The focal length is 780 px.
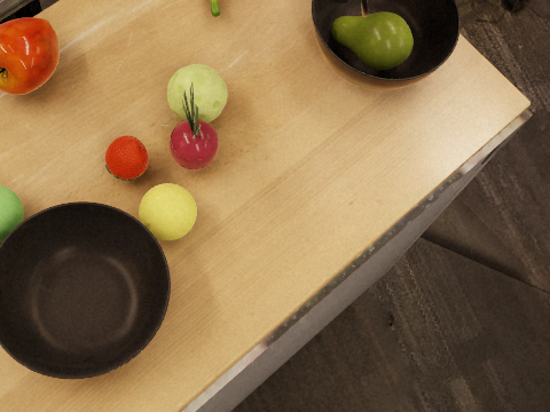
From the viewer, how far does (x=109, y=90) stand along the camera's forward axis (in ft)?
2.872

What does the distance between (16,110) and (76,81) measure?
7.2 centimetres

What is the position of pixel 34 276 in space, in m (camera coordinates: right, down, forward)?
(-0.241, 0.071, 0.786)

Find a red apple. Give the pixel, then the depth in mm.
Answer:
(13, 42), 800 mm

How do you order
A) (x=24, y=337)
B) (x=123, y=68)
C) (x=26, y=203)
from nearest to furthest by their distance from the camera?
(x=24, y=337) → (x=26, y=203) → (x=123, y=68)

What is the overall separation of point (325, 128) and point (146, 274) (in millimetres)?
264

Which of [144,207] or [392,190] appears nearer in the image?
[144,207]

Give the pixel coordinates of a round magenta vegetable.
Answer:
(180, 159)

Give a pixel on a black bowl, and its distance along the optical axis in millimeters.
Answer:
(59,268), 796 millimeters

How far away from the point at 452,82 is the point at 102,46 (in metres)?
0.410

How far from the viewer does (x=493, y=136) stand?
0.907 meters

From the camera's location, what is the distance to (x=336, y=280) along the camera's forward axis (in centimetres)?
84.6

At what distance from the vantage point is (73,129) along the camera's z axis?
2.805 ft

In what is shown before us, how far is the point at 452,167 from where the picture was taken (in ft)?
2.911

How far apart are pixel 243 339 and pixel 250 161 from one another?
19.7 cm

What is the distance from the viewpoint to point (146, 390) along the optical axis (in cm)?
76.9

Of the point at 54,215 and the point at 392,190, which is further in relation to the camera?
the point at 392,190

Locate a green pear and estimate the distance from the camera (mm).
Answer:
[383, 34], 861 mm

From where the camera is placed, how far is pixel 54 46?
2.745 feet

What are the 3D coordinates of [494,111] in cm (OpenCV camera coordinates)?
(25.8, -11.1, 91.8)

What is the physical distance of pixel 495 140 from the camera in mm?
926

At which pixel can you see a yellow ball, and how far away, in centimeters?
[162, 215], 77.4 centimeters

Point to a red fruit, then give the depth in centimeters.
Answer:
(119, 157), 80.0 centimeters
